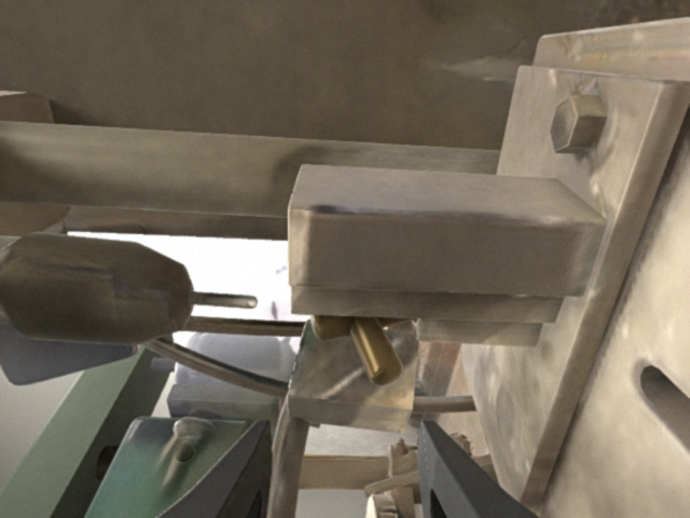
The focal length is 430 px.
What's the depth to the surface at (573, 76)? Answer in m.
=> 0.132 meters
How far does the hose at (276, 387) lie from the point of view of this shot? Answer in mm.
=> 292 millimeters
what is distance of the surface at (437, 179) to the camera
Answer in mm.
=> 131 millimeters
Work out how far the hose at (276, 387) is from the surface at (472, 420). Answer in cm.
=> 148.7 centimeters
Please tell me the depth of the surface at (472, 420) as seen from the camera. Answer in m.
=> 1.592 meters
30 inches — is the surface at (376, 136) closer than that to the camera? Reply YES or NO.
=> YES
